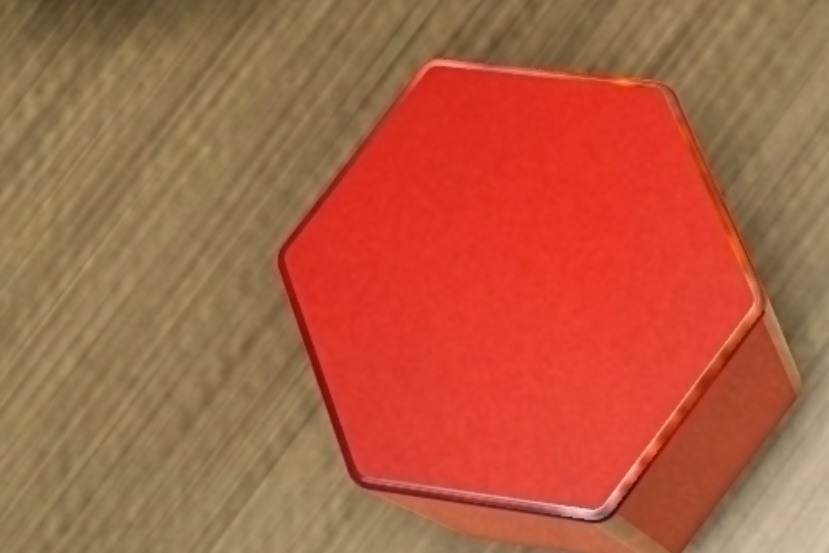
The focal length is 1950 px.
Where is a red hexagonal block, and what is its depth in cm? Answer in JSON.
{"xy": [599, 356], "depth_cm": 16.8}
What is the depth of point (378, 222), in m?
0.18
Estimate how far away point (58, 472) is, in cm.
22.2
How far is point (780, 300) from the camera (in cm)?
20.7
